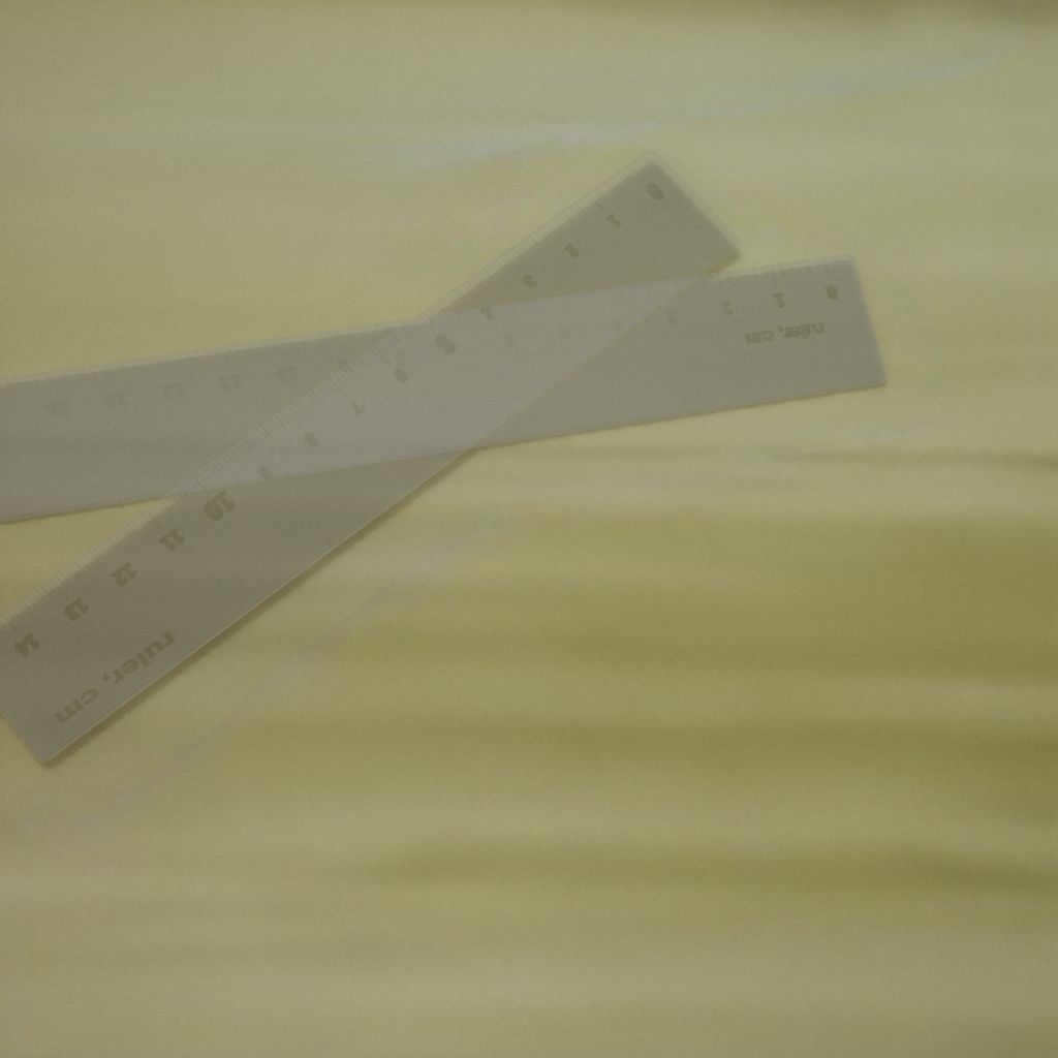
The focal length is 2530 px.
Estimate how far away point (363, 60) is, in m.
0.472
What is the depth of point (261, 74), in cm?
46.8
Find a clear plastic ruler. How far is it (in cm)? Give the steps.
Location: (389, 446)
Edge pixels: (308, 392), (392, 506)
Apparent span = √((392 − 308)² + (506 − 392)²) = 142 px
Physical span ≈ 2.6 cm
Distance = focal length × physical span / apparent span = 2530 × 2.6 / 142 = 46.3 cm
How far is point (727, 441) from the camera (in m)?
0.449
